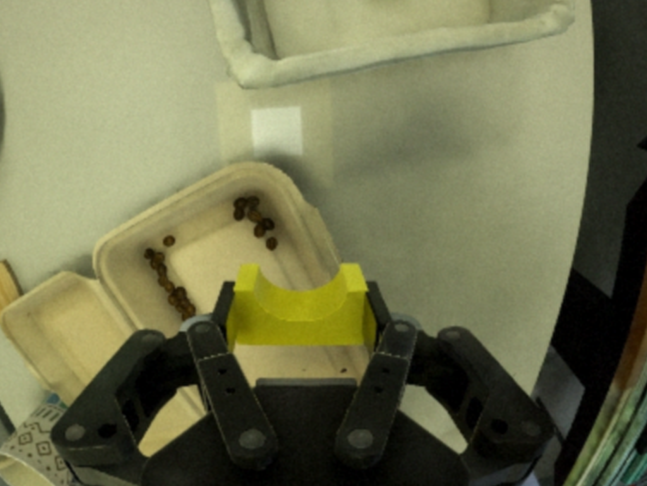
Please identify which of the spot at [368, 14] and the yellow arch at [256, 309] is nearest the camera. yellow arch at [256, 309]
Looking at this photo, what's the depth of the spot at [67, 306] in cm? 28.5
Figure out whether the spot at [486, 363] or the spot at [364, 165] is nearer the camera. spot at [486, 363]
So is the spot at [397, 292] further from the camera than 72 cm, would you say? no
